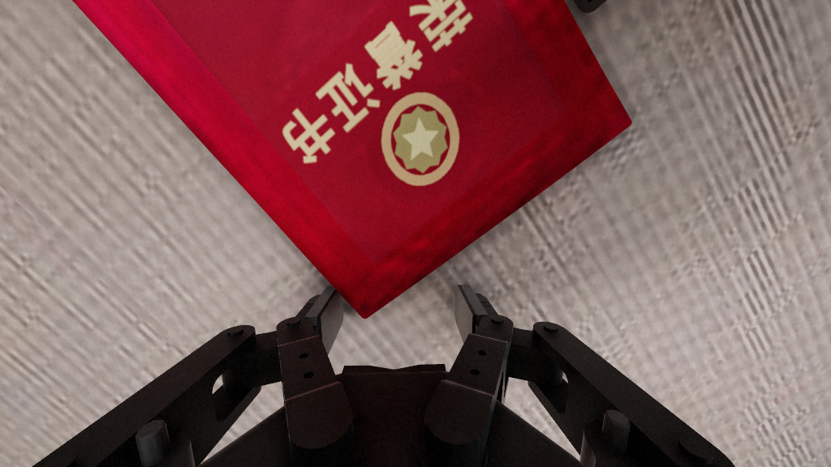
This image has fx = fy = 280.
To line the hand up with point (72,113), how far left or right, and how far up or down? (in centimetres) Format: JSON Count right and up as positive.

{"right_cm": -15.5, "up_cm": 9.7}

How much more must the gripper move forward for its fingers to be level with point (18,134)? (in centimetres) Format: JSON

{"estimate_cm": 0.7}

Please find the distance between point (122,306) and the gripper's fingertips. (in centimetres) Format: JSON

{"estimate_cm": 15.6}

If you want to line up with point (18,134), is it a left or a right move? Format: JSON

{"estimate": "left"}

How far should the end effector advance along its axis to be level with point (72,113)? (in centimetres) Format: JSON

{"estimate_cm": 0.6}

